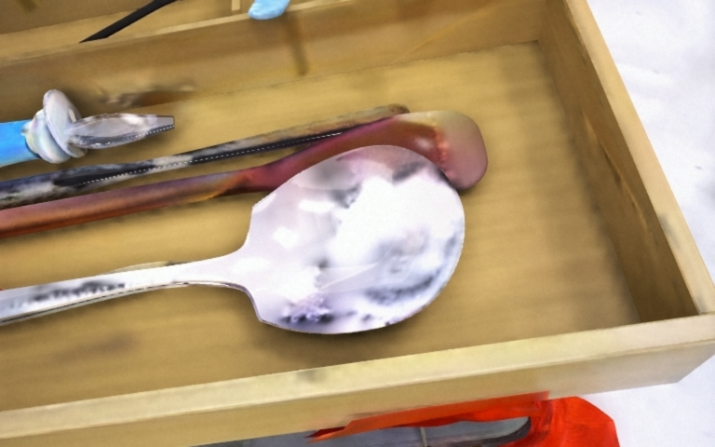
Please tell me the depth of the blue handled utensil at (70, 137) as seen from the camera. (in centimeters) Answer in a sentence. The z-distance from the camera to the blue handled utensil at (70, 137) is 24 centimetres.
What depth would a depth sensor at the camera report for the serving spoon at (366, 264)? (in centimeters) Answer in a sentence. The serving spoon at (366, 264) lies at roughly 20 centimetres from the camera.
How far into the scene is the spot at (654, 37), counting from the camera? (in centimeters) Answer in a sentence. The z-distance from the camera to the spot at (654, 37) is 39 centimetres.
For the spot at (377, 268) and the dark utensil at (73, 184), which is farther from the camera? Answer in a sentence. Between the spot at (377, 268) and the dark utensil at (73, 184), the one lying at greater depth is the dark utensil at (73, 184).
